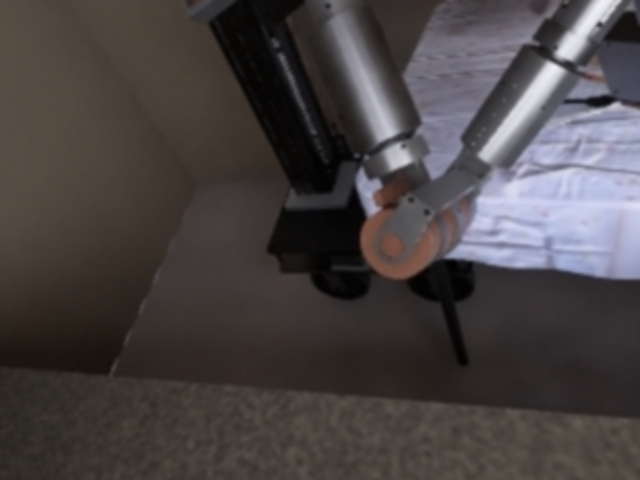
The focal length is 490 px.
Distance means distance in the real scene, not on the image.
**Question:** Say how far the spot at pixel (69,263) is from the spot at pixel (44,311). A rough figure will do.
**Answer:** about 18 cm

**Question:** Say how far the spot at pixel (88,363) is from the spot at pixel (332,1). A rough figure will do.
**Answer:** about 160 cm

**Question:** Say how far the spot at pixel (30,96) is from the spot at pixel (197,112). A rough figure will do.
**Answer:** about 63 cm

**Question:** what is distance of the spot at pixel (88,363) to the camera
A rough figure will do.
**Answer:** about 167 cm

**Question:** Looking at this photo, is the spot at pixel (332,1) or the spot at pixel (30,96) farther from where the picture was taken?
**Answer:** the spot at pixel (30,96)

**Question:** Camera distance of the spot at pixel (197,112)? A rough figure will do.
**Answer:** about 198 cm

